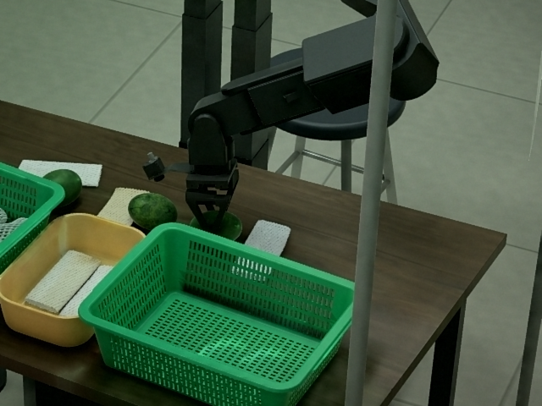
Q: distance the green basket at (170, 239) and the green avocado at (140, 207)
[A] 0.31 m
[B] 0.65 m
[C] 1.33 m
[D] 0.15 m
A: D
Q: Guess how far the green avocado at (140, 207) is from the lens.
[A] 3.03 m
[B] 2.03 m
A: A
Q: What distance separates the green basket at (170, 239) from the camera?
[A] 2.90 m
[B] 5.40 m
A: A
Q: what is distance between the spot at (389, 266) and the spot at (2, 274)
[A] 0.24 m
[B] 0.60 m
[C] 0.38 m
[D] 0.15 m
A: B
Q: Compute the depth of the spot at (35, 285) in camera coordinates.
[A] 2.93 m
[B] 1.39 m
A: A
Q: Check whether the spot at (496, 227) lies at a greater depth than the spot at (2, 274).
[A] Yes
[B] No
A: A
